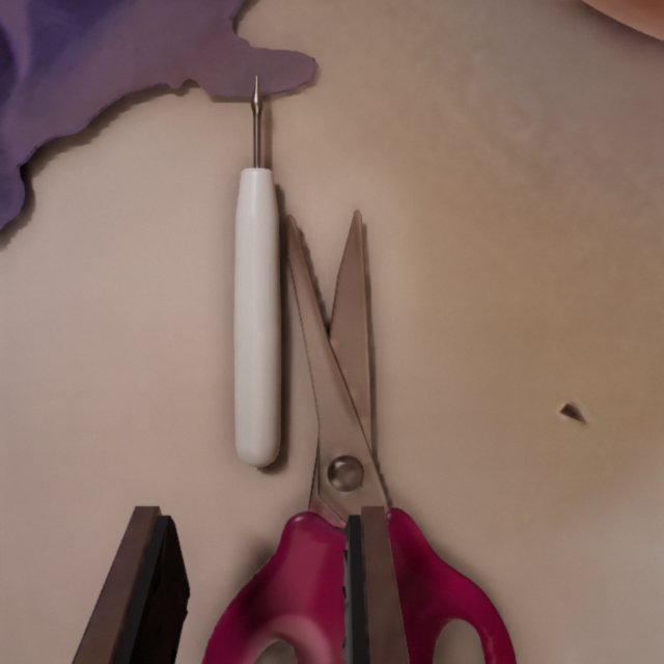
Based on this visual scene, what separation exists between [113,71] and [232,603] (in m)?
0.128

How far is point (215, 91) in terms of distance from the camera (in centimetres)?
12.7

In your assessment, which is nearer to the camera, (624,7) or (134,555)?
(134,555)

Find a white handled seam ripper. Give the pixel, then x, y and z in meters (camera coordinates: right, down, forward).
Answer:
[248, 383], at (-0.019, 0.012, 0.130)

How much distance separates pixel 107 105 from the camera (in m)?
0.127

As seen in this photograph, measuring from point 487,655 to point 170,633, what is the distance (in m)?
0.090

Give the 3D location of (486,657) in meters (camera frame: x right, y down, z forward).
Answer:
(0.040, 0.084, 0.148)

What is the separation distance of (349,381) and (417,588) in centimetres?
5.4

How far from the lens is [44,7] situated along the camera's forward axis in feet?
0.400

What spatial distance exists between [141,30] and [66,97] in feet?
0.071

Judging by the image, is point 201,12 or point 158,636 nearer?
point 158,636

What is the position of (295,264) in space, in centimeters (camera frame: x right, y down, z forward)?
(-0.8, -1.5, 13.1)

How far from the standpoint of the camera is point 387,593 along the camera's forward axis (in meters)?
0.085

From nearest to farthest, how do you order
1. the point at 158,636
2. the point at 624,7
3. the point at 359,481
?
1. the point at 158,636
2. the point at 624,7
3. the point at 359,481

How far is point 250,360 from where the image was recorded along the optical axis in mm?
129

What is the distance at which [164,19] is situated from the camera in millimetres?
123

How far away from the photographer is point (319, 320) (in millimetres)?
132

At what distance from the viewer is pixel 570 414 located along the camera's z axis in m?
0.141
